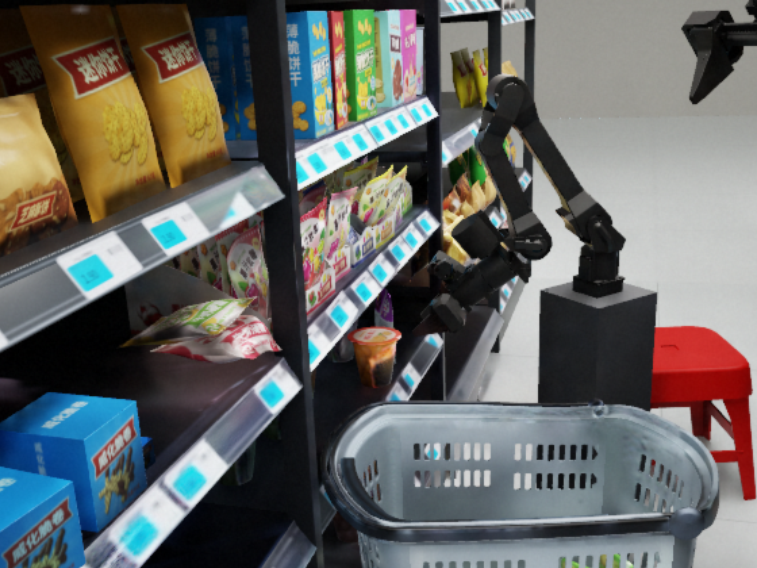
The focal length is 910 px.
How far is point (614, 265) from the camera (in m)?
1.56
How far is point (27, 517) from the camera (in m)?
0.61
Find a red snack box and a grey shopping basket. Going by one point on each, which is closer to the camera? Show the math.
Red snack box: at (337, 80), depth ≈ 121.2 cm
Grey shopping basket: at (540, 536), depth ≈ 103.9 cm
Depths: 103.9 < 121.2
Closer to the camera: grey shopping basket
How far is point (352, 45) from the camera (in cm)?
127.7
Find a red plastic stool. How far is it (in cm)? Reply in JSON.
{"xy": [704, 373], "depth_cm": 176.2}
